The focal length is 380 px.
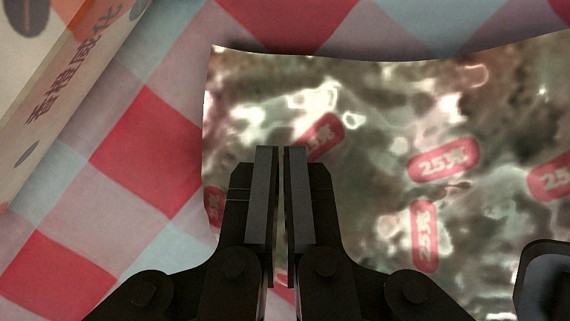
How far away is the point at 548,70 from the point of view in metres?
0.097

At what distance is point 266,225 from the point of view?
0.303 feet

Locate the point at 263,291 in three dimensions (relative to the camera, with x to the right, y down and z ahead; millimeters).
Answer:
(-5, 31, 89)

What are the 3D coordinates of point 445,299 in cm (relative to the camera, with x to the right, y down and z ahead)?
(3.3, 2.9, 7.8)

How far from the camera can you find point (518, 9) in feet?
0.450

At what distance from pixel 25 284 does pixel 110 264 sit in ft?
0.128

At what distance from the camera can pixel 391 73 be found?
0.107 meters

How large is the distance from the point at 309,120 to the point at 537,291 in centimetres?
7.4

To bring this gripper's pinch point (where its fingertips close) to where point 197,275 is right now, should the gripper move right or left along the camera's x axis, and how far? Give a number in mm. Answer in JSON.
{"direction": "left", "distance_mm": 19}

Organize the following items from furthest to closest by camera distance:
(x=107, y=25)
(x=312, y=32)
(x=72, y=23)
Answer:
(x=312, y=32) > (x=107, y=25) > (x=72, y=23)

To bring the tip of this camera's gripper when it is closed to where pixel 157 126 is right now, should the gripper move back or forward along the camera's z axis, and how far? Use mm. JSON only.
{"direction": "forward", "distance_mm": 27}

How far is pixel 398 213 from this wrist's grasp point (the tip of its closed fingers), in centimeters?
3.8

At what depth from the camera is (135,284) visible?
0.263ft

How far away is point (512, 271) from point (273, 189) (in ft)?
0.240

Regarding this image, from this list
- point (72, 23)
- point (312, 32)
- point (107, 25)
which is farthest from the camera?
point (312, 32)

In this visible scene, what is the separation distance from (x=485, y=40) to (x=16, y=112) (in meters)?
0.153

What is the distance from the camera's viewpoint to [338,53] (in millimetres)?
140

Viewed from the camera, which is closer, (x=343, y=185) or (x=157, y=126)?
(x=343, y=185)

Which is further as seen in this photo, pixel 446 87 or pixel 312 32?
pixel 312 32

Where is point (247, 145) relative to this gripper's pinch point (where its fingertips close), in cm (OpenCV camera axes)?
(-1.1, -1.2, 0.8)

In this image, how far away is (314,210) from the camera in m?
0.101

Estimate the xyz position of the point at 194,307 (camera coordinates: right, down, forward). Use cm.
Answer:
(-2.0, 3.2, 8.2)

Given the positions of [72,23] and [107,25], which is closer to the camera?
[72,23]

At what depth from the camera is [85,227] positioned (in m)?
0.160

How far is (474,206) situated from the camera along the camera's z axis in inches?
4.30

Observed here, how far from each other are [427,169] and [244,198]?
5.4 cm

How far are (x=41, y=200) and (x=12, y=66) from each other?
0.288ft
